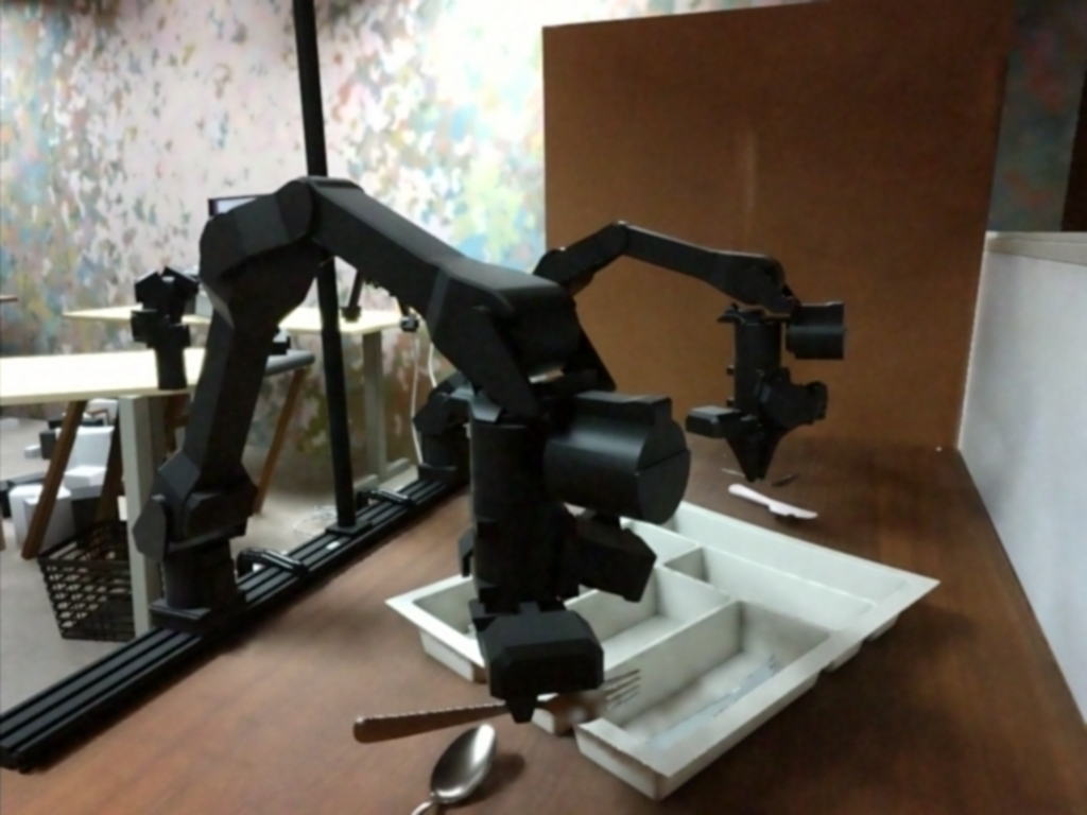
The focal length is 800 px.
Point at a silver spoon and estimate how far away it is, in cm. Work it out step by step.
Location: (458, 769)
Edges: (438, 804), (489, 726)
Apparent span = sqrt((489 - 438)**2 + (804 - 726)**2) = 93 px
Real span ~ 6.6 cm
Depth = focal length * real span / apparent span = 800 * 6.6 / 93 = 56.8 cm
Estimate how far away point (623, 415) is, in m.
0.422
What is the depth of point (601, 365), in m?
0.478
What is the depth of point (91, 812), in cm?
54.4
